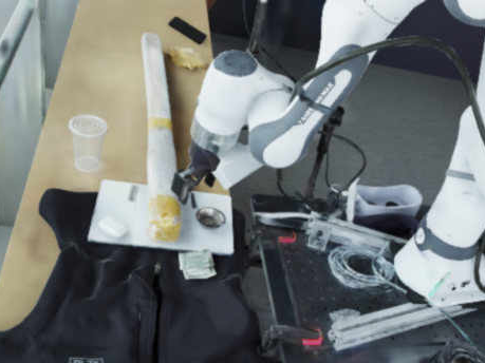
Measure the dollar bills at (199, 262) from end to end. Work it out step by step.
True span ≈ 7.0 cm
Endpoints: (179, 266), (213, 261)
Span in pixels = √((213 - 179)² + (266 - 261)²) = 34 px
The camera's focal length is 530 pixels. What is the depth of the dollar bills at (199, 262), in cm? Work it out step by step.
Distance = focal length · true span / span in pixels = 530 · 7.0 / 34 = 109.1 cm
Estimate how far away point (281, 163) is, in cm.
89.5
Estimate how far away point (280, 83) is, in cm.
92.3
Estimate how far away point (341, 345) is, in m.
1.002
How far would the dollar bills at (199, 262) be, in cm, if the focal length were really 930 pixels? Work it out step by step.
Distance = focal length · true span / span in pixels = 930 · 7.0 / 34 = 191.5 cm
